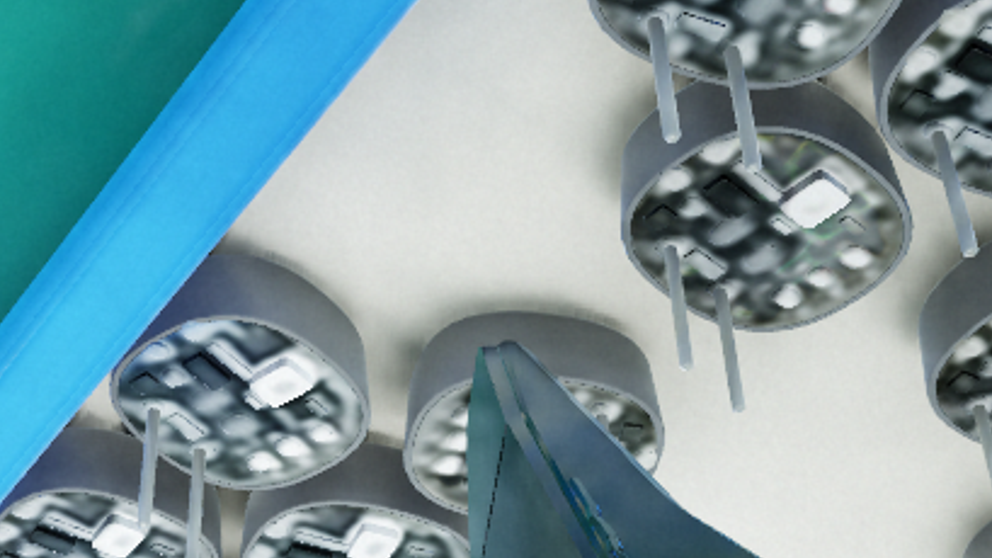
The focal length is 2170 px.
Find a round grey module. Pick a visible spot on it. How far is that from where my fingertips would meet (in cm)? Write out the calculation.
Where the fingertips would meet: pixel (211, 324), depth ~ 14.7 cm
Round grey module: pixel (238, 420), depth ~ 23.1 cm
Ahead = object depth - fingertip depth = 23.1 - 14.7 = 8.4 cm
Right of the fingertips ~ 0.2 cm
Down from the fingertips ~ 1.2 cm
Distance = sqrt(ahead**2 + right**2 + down**2) = sqrt(8.4**2 + 0.2**2 + 1.2**2) = 8.5 cm
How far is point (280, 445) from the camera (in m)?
0.234
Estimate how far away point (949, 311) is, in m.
0.222
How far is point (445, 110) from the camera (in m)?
0.215
